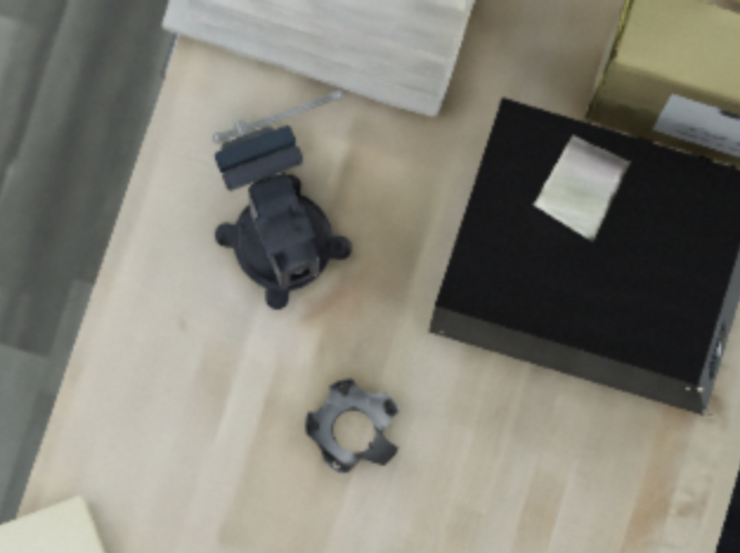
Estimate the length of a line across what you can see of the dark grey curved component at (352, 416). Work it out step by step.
Real size ≈ 11.0 cm
Edges: (352, 378), (352, 470)
Size in the image = 470 - 378 = 92 px
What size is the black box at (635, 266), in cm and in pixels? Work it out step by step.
Real size ≈ 34.4 cm
Edges: (463, 214), (739, 298)
Size in the image = √((739 - 463)² + (298 - 214)²) = 288 px
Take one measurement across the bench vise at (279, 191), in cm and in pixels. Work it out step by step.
Real size ≈ 22.8 cm
Edges: (275, 113), (287, 304)
Size in the image = √((287 - 275)² + (304 - 113)²) = 191 px
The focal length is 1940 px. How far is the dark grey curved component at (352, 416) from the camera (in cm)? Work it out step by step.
Distance from the camera = focal length × real size / size in the image = 1940 × 11.0 / 92 = 232.0 cm
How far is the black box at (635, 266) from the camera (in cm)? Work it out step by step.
Distance from the camera = focal length × real size / size in the image = 1940 × 34.4 / 288 = 231.7 cm
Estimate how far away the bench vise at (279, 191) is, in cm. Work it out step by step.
Distance from the camera = focal length × real size / size in the image = 1940 × 22.8 / 191 = 231.6 cm
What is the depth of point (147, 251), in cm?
235.0
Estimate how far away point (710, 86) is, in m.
2.16
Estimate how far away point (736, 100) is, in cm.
215.8
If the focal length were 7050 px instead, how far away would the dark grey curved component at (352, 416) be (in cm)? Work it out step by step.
Distance from the camera = focal length × real size / size in the image = 7050 × 11.0 / 92 = 842.9 cm
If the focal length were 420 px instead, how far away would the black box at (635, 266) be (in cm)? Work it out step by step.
Distance from the camera = focal length × real size / size in the image = 420 × 34.4 / 288 = 50.2 cm
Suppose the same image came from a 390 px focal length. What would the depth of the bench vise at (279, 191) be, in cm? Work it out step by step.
Distance from the camera = focal length × real size / size in the image = 390 × 22.8 / 191 = 46.6 cm
